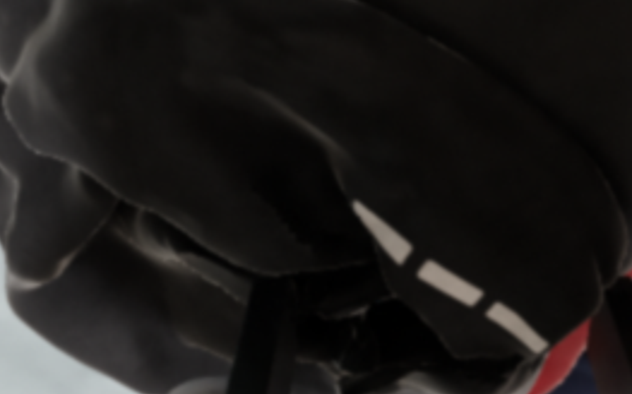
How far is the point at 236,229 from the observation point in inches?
5.79

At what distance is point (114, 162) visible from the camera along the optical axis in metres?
0.147

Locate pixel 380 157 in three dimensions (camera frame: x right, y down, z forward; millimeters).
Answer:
(11, -7, 122)

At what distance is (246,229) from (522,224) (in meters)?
0.053

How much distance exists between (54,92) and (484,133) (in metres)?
0.079

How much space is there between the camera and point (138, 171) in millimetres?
147

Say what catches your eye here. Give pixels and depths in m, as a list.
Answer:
- black cap (527, 25): 0.116 m

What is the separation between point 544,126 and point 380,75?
0.028m

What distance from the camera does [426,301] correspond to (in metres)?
0.137

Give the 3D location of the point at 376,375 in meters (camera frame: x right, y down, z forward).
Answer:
(0.013, 0.036, 0.151)

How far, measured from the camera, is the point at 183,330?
22.5 cm

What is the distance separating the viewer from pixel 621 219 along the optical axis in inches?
4.93

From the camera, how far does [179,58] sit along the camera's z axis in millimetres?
128

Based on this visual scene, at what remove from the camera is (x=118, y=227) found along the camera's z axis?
20.1 centimetres
